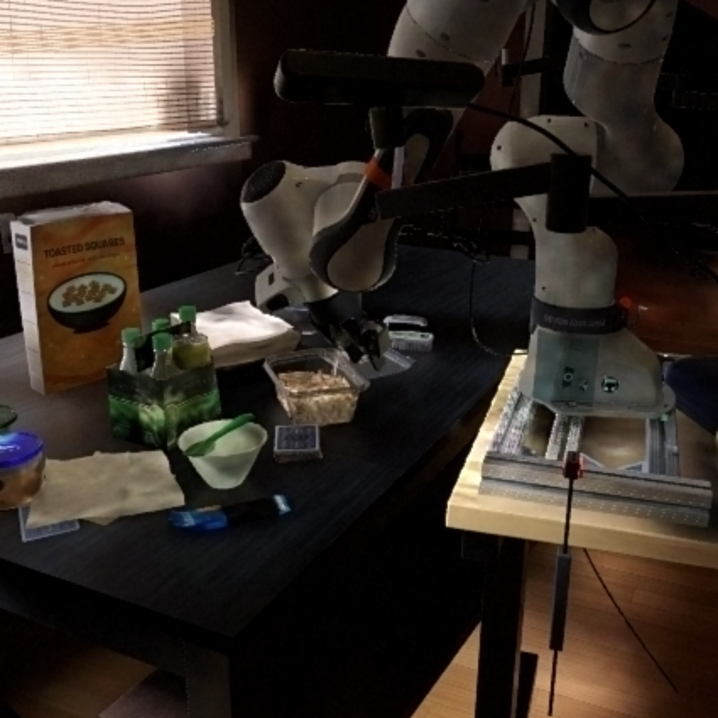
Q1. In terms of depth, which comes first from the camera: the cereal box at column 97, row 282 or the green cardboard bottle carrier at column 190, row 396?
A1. The green cardboard bottle carrier

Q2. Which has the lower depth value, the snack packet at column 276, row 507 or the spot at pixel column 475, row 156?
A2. The snack packet at column 276, row 507

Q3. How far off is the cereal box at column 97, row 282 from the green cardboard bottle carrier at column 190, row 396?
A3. 35.2 cm

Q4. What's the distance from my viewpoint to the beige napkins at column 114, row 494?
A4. 111.9 cm

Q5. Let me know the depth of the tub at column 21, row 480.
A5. 109.8 cm

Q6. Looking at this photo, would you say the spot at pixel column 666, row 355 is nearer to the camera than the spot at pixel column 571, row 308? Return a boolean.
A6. False

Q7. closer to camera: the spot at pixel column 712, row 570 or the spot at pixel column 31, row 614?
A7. The spot at pixel column 31, row 614

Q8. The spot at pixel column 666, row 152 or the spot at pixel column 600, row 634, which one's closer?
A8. The spot at pixel column 666, row 152

